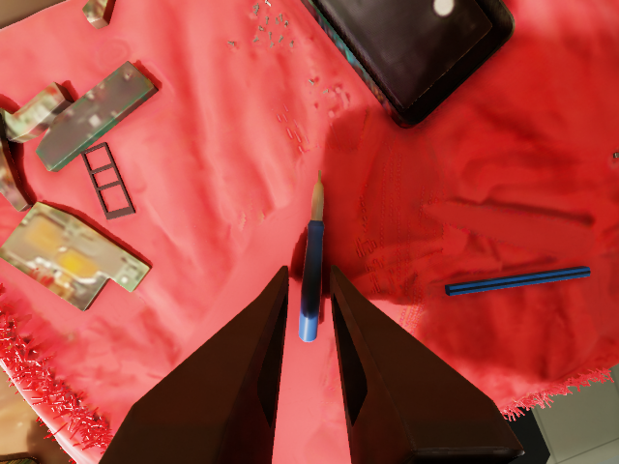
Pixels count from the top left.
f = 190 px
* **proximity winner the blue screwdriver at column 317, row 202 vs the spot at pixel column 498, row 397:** blue screwdriver at column 317, row 202
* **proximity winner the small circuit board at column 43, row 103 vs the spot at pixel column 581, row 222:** small circuit board at column 43, row 103
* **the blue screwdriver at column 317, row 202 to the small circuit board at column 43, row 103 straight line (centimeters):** 14.6
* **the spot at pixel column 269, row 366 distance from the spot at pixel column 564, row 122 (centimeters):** 20.3
